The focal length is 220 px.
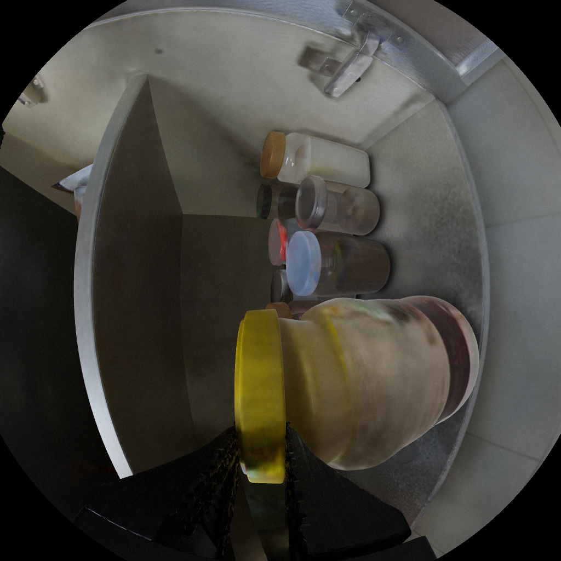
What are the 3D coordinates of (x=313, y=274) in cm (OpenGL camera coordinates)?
(3.2, 0.5, -20.8)

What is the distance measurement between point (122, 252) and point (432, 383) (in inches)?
9.93

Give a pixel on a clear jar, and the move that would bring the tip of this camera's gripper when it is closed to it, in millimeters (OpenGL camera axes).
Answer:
[362, 270], offset (96, 86, -133)

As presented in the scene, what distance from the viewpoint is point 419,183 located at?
0.189 metres

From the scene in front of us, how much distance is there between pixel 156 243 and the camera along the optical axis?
0.284 meters

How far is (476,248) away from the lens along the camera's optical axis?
0.441 ft

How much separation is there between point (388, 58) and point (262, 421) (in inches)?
10.81

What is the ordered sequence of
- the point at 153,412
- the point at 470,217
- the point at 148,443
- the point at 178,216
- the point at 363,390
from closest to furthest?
the point at 363,390 → the point at 470,217 → the point at 148,443 → the point at 153,412 → the point at 178,216

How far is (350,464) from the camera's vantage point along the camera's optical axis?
92 millimetres

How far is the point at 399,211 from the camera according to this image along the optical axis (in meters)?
0.225

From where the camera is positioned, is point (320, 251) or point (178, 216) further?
point (178, 216)

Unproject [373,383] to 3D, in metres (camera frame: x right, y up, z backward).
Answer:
(0.044, -0.049, -0.090)

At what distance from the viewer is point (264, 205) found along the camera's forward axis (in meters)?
0.319

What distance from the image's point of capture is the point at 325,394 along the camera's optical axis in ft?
0.290

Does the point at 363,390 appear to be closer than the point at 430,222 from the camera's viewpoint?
Yes

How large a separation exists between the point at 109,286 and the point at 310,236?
189 millimetres

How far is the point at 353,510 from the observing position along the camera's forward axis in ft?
0.086

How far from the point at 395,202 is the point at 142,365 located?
0.349m
